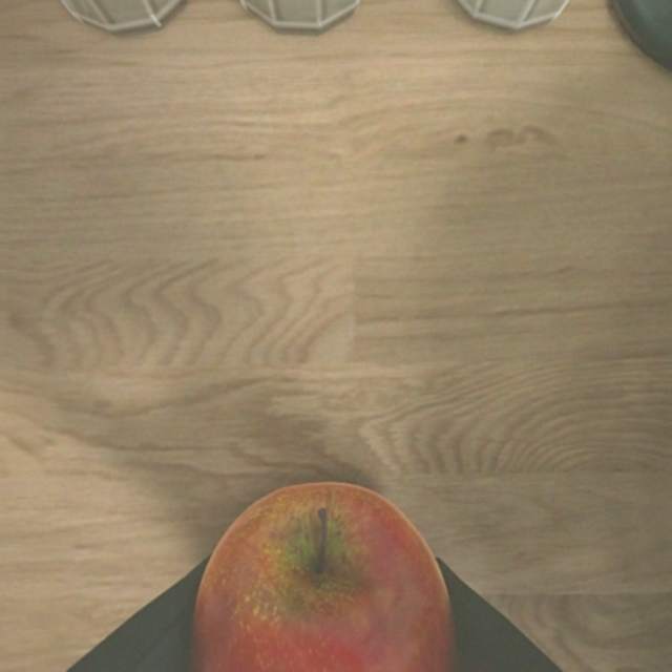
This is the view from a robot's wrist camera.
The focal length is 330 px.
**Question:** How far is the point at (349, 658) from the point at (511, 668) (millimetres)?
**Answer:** 38 mm

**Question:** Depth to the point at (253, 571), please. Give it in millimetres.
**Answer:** 87 mm

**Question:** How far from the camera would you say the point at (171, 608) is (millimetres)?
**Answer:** 93 mm

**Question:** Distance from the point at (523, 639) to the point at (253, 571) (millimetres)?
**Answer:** 71 mm

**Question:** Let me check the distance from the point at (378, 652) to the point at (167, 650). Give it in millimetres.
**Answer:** 55 mm

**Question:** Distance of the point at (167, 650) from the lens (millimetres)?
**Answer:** 85 mm

